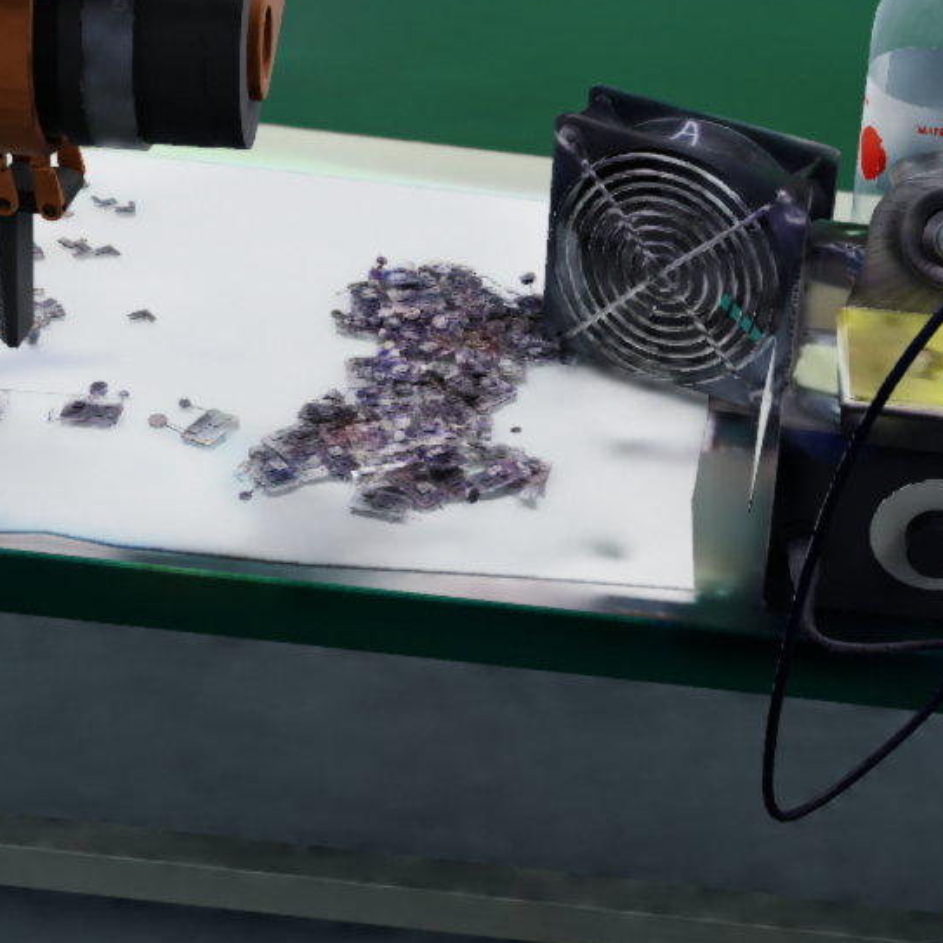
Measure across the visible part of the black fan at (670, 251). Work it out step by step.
True size ≈ 12.7 cm
Edges: (636, 373), (710, 113)
Size in the image = √((710 - 636)² + (373 - 113)²) = 270 px
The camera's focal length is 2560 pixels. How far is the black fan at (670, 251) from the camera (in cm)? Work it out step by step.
Distance from the camera = focal length × true size / size in the image = 2560 × 12.7 / 270 = 120.4 cm
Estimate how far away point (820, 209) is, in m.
1.148
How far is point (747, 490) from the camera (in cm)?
112.0
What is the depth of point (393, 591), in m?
1.037
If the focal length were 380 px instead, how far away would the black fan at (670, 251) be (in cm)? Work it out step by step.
Distance from the camera = focal length × true size / size in the image = 380 × 12.7 / 270 = 17.9 cm
